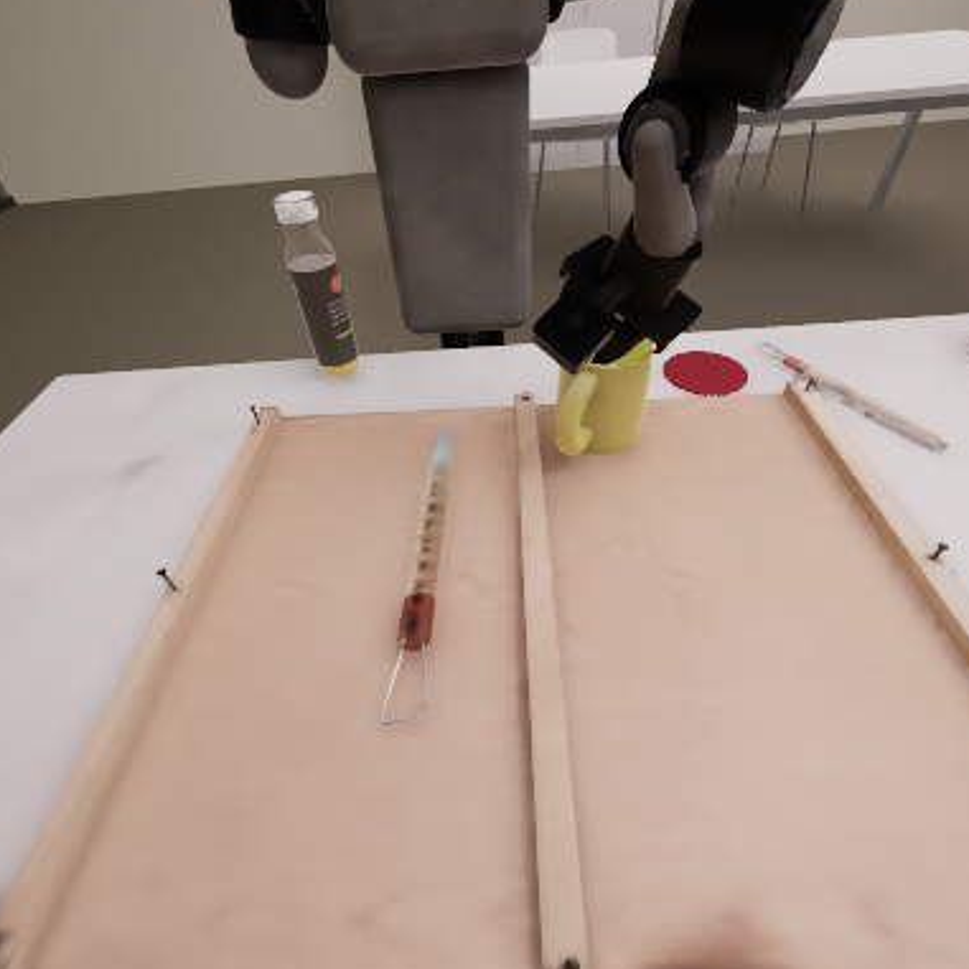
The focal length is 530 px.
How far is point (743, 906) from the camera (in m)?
0.26
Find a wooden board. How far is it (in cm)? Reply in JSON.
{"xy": [611, 822], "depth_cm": 28.6}
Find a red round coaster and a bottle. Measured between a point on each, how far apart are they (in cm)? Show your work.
Red round coaster: pixel (710, 372), depth ≈ 58.8 cm
Bottle: pixel (303, 263), depth ≈ 53.6 cm
Gap in the image plane ≈ 44.2 cm
Depth gap = 58.8 - 53.6 = 5.2 cm
Total distance = √(gap in the image plane² + depth gap²) = √(44.2² + 5.2²) = 44.5 cm
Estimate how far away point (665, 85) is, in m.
0.30
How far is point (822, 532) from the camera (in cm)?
41.6
